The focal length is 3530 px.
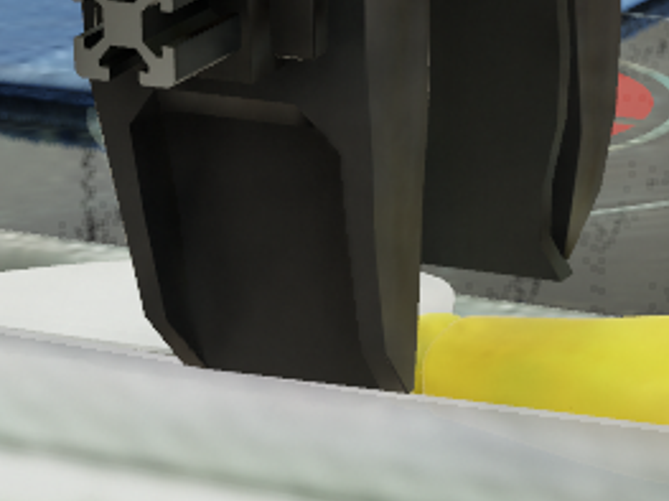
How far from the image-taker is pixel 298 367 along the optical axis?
13.29 inches

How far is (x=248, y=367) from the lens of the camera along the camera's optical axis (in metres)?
0.340

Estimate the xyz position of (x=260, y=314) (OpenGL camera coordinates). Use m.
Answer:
(-0.007, -0.006, -0.337)

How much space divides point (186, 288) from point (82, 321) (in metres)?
0.077

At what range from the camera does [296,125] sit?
0.326m

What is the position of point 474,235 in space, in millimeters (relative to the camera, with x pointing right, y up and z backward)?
(14, 2, -365)

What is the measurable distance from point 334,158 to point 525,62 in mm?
37

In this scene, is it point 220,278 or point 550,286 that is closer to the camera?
point 220,278

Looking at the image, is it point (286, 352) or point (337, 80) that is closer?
point (337, 80)

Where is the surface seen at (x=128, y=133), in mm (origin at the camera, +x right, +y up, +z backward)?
(-19, 11, -328)

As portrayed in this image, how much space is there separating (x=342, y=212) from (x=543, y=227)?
3.9 centimetres

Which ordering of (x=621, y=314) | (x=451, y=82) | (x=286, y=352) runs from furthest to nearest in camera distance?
(x=621, y=314), (x=451, y=82), (x=286, y=352)

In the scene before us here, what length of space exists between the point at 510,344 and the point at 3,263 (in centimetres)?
8.1

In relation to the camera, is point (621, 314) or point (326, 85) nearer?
point (326, 85)

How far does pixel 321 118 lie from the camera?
31.7 cm

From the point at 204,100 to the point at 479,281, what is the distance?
0.105 meters

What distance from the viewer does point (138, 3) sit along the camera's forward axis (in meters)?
0.299

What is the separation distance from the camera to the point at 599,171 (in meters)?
0.367

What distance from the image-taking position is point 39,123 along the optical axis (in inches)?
19.35

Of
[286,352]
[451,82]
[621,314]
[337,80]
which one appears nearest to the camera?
[337,80]

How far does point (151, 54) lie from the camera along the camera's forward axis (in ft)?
0.984

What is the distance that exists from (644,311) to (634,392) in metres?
0.043

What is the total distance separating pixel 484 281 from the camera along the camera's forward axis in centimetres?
42.4
